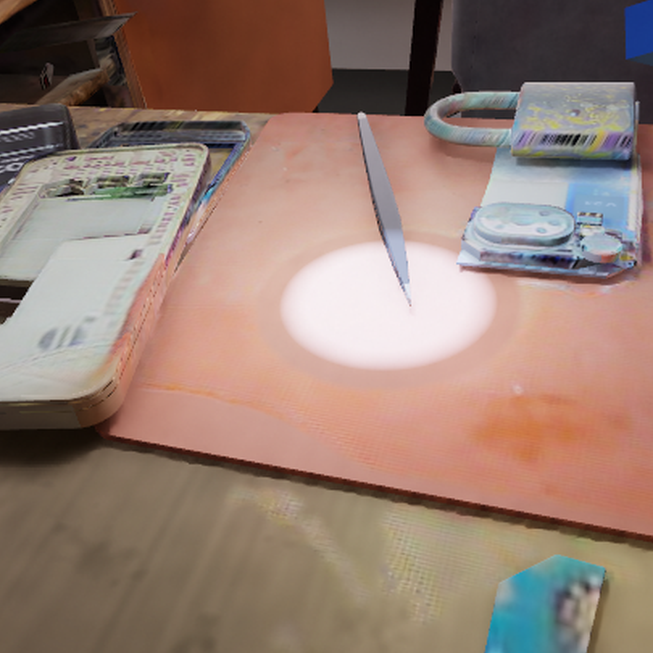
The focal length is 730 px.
the point at 57,118 vs the weathered padlock seen at 550,126, which is further away -> The point at 57,118
the dark grey tweezers seen at 392,223 vs the point at 60,368, which is further away -> The dark grey tweezers seen at 392,223
the point at 255,266 vs the point at 339,352, which is further away -> The point at 255,266
the point at 265,318 vs the point at 608,516, which is further away -> The point at 265,318
